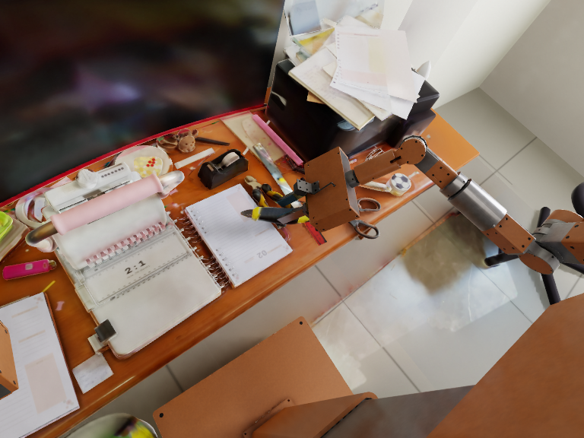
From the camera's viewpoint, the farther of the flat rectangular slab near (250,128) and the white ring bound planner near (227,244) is the flat rectangular slab.
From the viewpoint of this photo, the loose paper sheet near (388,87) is 0.790 meters away.
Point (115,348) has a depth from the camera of 0.593 meters.
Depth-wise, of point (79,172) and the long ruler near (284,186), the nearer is point (79,172).
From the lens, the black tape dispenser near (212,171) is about 0.800 meters away.
